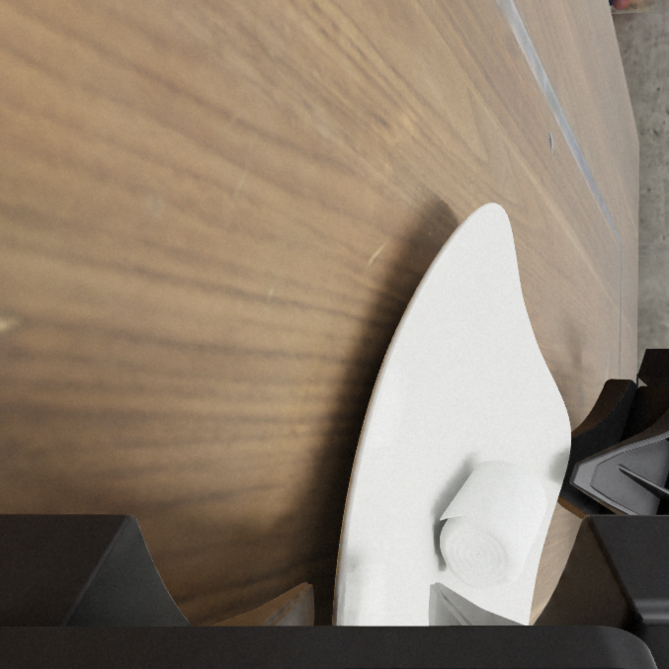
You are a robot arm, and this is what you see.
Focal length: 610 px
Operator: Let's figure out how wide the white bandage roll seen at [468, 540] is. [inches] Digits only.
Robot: 1.4
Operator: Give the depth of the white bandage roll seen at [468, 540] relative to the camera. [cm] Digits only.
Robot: 23.0
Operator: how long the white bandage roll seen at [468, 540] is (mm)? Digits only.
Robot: 53
